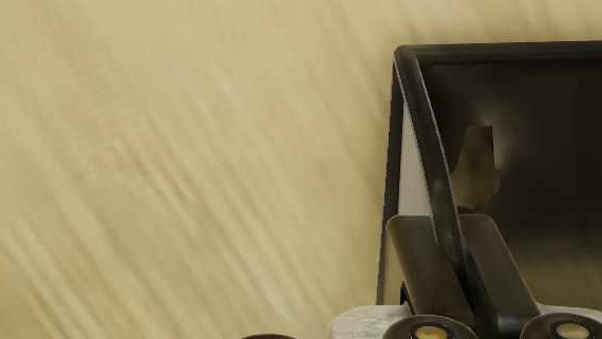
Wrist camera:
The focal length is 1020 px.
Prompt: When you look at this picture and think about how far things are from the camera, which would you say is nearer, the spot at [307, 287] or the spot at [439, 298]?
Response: spot at [439, 298]

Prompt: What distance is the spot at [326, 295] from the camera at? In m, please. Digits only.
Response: 0.222

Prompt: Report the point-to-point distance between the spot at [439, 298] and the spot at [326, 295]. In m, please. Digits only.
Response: 0.084

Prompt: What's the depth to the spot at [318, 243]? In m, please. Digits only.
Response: 0.217

